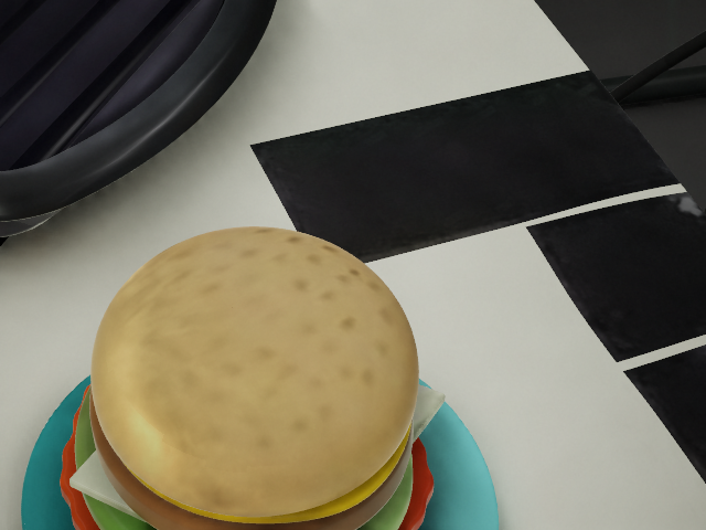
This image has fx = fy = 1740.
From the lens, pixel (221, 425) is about 32.6 cm away.
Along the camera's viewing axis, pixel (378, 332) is 34.3 cm out.
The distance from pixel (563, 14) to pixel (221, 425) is 151.5 cm.
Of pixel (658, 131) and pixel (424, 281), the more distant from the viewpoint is pixel (658, 131).
